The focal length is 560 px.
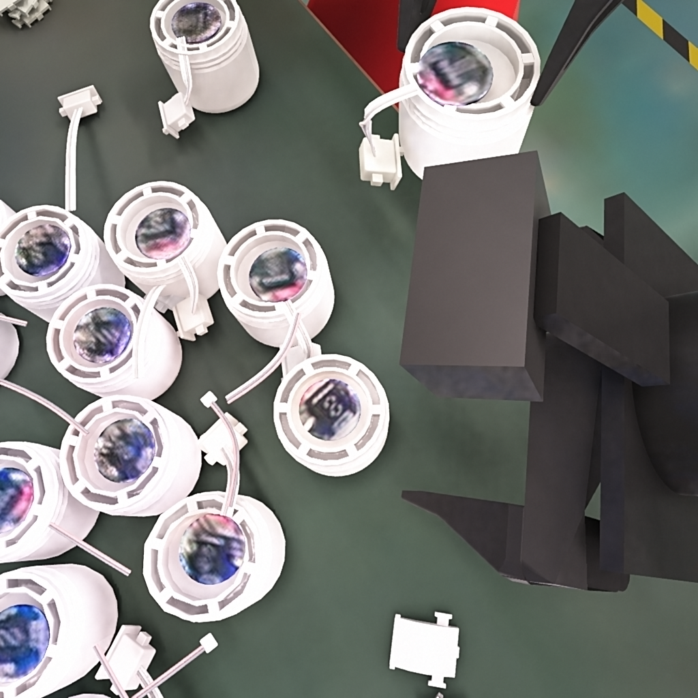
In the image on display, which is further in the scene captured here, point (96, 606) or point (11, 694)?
point (96, 606)

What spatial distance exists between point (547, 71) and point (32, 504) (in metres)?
0.28

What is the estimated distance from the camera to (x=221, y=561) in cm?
23.7

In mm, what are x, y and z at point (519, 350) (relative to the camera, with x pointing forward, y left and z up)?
(94, -28, 0)

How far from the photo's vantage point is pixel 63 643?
0.758 ft

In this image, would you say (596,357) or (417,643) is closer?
(596,357)

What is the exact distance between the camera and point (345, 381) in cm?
26.5

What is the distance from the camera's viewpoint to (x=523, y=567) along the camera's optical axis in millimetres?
150

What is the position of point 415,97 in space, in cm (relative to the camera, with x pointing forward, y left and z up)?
(21.9, -2.6, 9.8)

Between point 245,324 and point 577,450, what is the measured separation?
0.589ft

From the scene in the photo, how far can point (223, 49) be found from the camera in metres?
0.32

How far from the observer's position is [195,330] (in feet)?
0.99

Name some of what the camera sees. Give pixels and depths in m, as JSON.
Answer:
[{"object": "white cylinder housing", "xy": [347, 407], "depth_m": 0.255}]

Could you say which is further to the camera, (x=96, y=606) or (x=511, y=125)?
(x=96, y=606)

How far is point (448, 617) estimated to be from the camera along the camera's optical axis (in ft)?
0.88

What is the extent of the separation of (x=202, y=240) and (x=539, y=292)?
22.0cm

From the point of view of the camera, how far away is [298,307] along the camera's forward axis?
27.1cm

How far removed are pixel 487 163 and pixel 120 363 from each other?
21.5 cm
